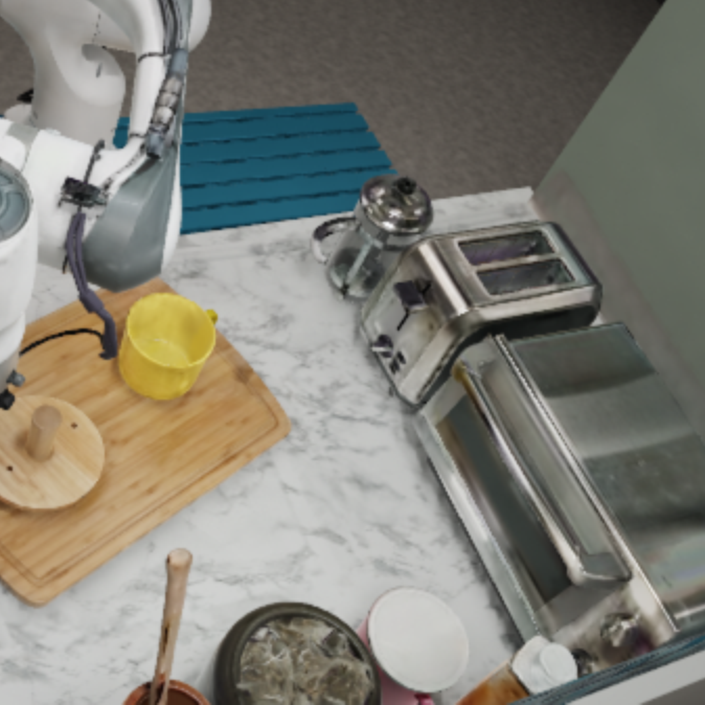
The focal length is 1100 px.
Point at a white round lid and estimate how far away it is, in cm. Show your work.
Position in the image: (434, 653)
Edges: (376, 598), (457, 679)
Size in the image = sqrt((457 - 376)**2 + (679 - 598)**2) = 115 px
Actual size ~ 11.3 cm
Depth = focal length * actual size / size in the image = 1100 * 11.3 / 115 = 108.1 cm
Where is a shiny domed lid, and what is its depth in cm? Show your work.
Position in the image: (388, 206)
Edges: (359, 205), (430, 205)
Size in the image = 430 - 359 = 71 px
Actual size ~ 9.3 cm
Depth = focal length * actual size / size in the image = 1100 * 9.3 / 71 = 144.1 cm
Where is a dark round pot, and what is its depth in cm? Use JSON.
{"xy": [222, 678], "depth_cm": 100.8}
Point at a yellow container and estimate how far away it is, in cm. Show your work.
Position in the image: (164, 325)
Edges: (140, 395), (186, 297)
Size in the image = sqrt((186 - 140)**2 + (395 - 297)**2) = 108 px
Actual size ~ 13.0 cm
Depth = focal length * actual size / size in the image = 1100 * 13.0 / 108 = 132.4 cm
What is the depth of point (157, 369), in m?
1.271
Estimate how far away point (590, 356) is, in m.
1.289
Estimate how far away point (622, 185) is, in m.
1.612
